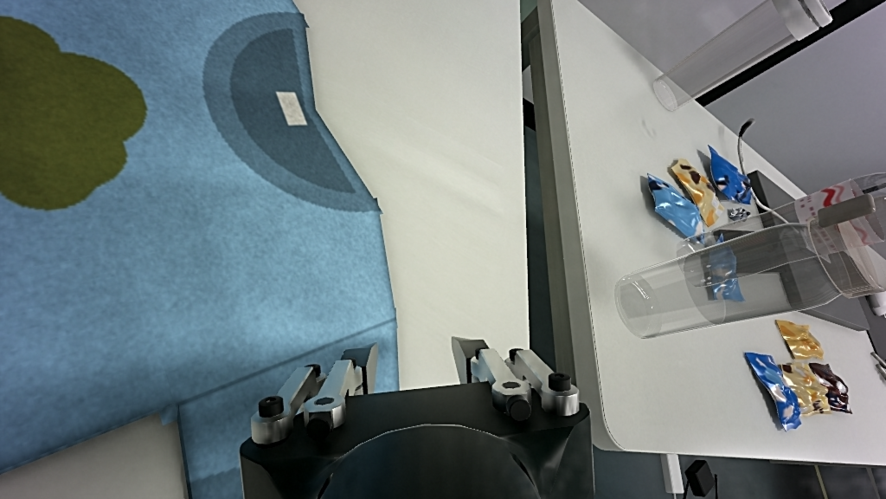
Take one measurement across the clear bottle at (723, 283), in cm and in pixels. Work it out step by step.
True size ~ 6.3 cm
Opposite edges: (714, 245), (734, 323)
Apparent size = sqrt((734 - 714)**2 + (323 - 245)**2) = 81 px
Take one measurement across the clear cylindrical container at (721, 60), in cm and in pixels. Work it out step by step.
True size ~ 6.0 cm
Opposite edges: (709, 40), (732, 77)
Apparent size = sqrt((732 - 709)**2 + (77 - 40)**2) = 44 px
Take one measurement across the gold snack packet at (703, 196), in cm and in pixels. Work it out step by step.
True size ~ 10.7 cm
Opposite edges: (680, 158), (717, 219)
Apparent size = sqrt((717 - 680)**2 + (219 - 158)**2) = 71 px
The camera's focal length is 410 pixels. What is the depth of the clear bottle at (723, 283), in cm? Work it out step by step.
Depth = focal length * true size / apparent size = 410 * 6.3 / 81 = 31.9 cm
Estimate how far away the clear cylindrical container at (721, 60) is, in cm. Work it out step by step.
Depth = focal length * true size / apparent size = 410 * 6.0 / 44 = 55.9 cm
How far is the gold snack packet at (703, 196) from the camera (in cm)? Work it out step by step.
Depth = focal length * true size / apparent size = 410 * 10.7 / 71 = 61.8 cm
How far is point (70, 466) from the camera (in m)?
0.159
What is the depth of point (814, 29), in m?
0.509
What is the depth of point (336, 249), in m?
0.246
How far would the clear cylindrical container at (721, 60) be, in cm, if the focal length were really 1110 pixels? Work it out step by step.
Depth = focal length * true size / apparent size = 1110 * 6.0 / 44 = 151.4 cm
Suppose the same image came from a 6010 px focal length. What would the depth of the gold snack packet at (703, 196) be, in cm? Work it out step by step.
Depth = focal length * true size / apparent size = 6010 * 10.7 / 71 = 905.7 cm
